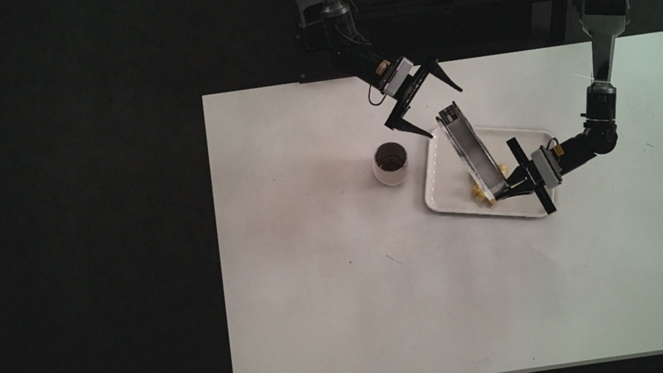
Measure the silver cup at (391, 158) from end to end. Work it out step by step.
Actual span ≈ 8.8 cm
Opposite edges: (391, 141), (391, 185)
Apparent span = 185 - 141 = 44 px
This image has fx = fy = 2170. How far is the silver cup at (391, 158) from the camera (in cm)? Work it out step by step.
Depth = focal length * actual span / apparent span = 2170 * 8.8 / 44 = 434.0 cm
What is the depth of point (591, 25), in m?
4.15
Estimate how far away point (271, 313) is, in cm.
432.3
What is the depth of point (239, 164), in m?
4.46
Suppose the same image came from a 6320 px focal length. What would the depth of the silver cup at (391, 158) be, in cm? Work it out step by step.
Depth = focal length * actual span / apparent span = 6320 * 8.8 / 44 = 1264.0 cm
